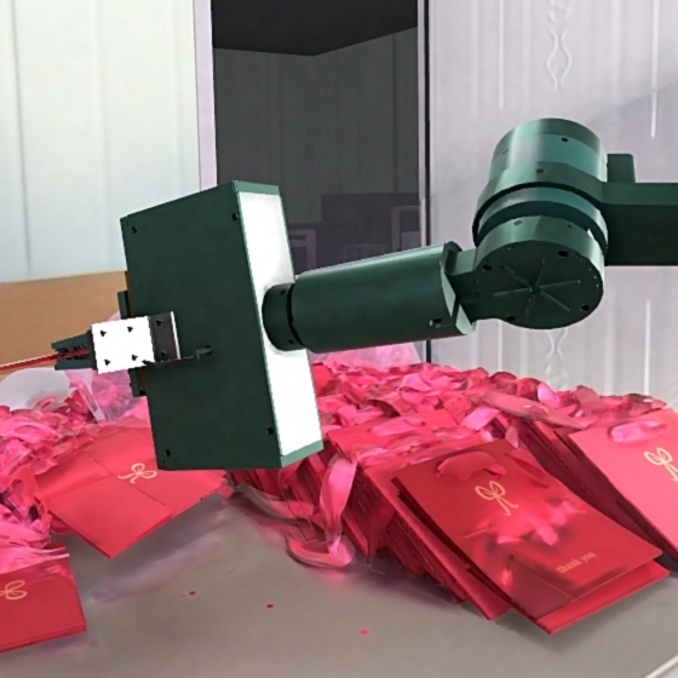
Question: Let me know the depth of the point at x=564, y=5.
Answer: ~173 cm.

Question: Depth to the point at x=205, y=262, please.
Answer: ~38 cm.

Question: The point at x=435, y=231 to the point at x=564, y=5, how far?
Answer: ~71 cm.

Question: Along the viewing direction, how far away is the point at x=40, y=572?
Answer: ~54 cm.

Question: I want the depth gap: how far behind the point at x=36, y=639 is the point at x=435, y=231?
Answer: ~173 cm.

